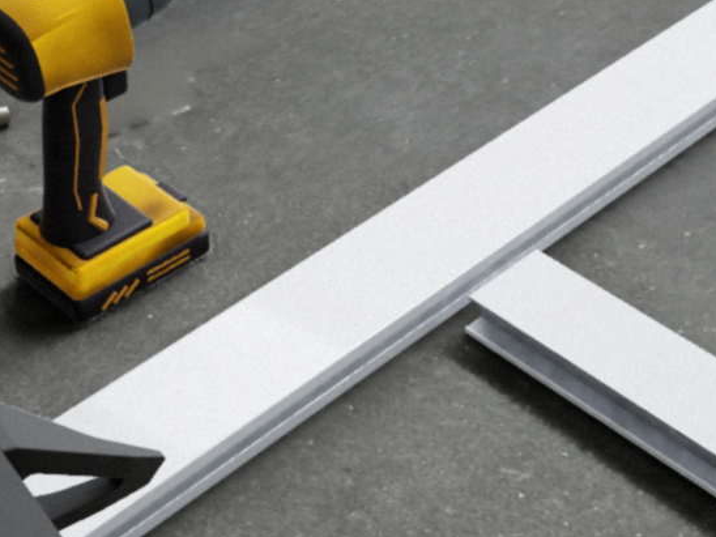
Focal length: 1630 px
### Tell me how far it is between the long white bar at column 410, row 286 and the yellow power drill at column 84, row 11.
28.7 cm.

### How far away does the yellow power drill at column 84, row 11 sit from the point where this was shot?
98.9 cm.

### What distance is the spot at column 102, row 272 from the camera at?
110.4 cm.

